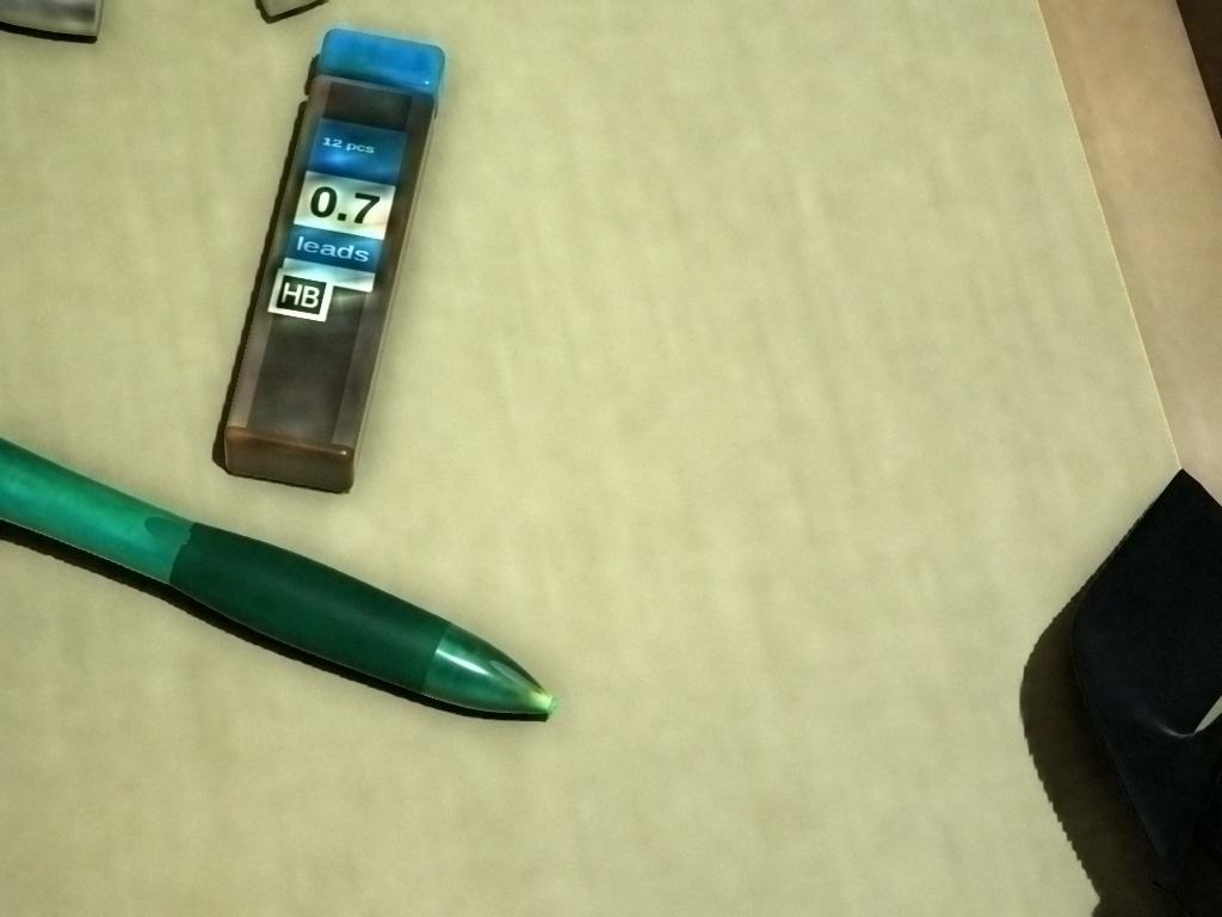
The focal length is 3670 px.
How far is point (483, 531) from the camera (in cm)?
52.9
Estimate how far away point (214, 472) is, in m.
0.531
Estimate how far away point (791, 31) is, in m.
0.575
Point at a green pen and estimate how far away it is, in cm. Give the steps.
Location: (106, 528)
Opposite edges: (254, 630), (287, 549)
Size in pixels = √((287 - 254)² + (630 - 549)²) = 87 px
Physical size ≈ 1.2 cm
Depth = focal length · physical size / size in pixels = 3670 · 1.2 / 87 = 50.6 cm
